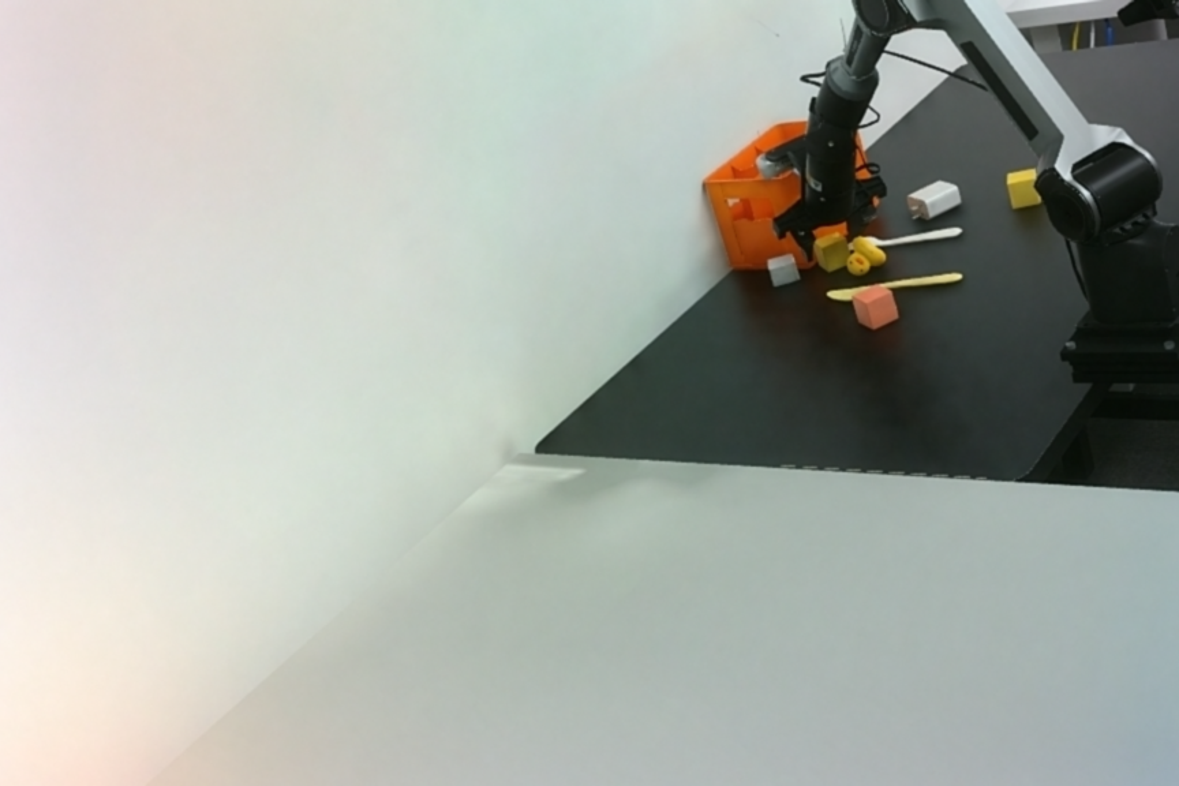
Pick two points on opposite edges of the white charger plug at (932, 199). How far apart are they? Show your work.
Physical span ≈ 6.8 cm
Edges: (910, 211), (957, 188)
Apparent span = sqrt((957 - 910)^2 + (211 - 188)^2) = 52 px
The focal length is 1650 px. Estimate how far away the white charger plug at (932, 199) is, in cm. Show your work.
Depth = focal length * physical span / apparent span = 1650 * 6.8 / 52 = 215.8 cm
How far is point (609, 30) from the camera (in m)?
1.97
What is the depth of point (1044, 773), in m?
1.14
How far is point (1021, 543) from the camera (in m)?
1.39
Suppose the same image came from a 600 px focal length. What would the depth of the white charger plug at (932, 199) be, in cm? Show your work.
Depth = focal length * physical span / apparent span = 600 * 6.8 / 52 = 78.5 cm
